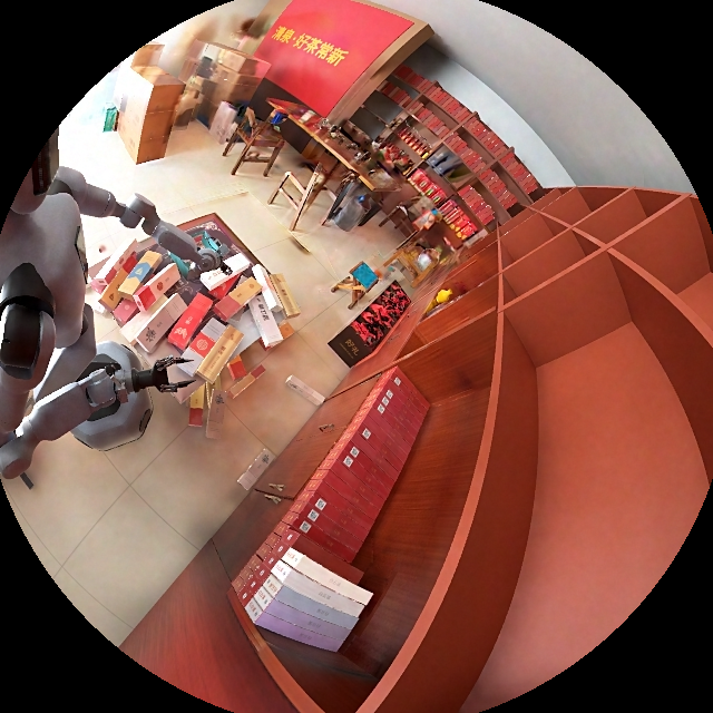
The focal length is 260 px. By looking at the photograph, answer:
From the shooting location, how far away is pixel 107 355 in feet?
2.812

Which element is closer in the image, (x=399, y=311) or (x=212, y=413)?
(x=212, y=413)

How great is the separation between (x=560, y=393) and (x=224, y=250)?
4.522ft

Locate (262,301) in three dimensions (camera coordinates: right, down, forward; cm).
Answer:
(-49.9, -29.2, 129.4)

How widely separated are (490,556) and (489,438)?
0.238 meters

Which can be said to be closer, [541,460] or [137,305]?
[541,460]

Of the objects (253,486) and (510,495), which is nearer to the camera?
(510,495)

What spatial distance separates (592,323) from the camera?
68.3 centimetres

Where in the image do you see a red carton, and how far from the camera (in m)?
(313,485), 0.824 m

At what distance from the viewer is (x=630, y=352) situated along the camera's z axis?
518mm

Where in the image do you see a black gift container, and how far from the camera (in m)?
[377,325], 2.037 m

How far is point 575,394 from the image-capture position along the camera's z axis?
640 mm

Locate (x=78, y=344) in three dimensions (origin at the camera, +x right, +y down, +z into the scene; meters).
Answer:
(-0.793, -0.033, 0.433)

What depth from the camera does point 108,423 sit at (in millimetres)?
773

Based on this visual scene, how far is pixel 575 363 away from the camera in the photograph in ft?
2.392

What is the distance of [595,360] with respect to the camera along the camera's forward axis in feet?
2.126

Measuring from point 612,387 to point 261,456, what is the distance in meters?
1.703

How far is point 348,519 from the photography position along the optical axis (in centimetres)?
80.0

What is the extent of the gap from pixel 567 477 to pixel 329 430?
1.023 metres
